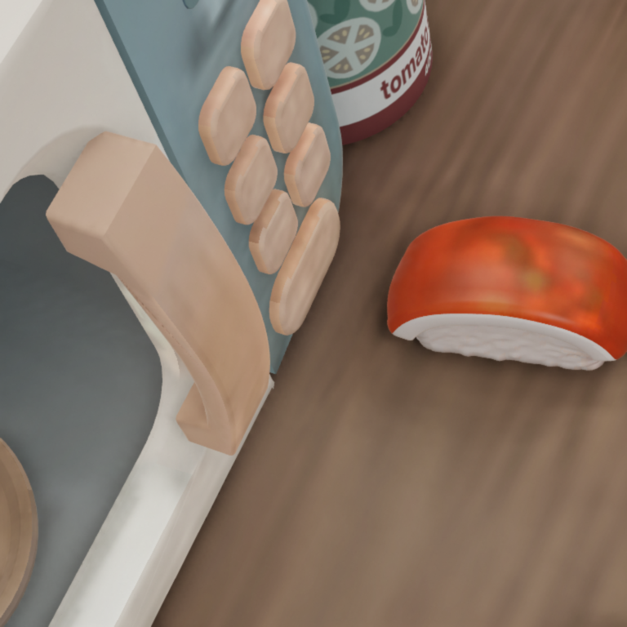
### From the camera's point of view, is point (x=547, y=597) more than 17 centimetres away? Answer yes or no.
Yes

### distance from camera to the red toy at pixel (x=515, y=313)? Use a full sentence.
Seen from the camera, the red toy at pixel (x=515, y=313) lies at a depth of 30.3 centimetres.

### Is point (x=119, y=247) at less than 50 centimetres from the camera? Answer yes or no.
Yes

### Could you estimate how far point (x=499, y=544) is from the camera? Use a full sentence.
The estimated depth of point (x=499, y=544) from the camera is 30.6 centimetres.

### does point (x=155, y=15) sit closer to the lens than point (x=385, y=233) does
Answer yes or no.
Yes

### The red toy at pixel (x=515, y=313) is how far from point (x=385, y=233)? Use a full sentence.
Between point (x=385, y=233) and the red toy at pixel (x=515, y=313), the distance is 6.2 centimetres.

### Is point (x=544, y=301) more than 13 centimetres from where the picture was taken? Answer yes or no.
Yes

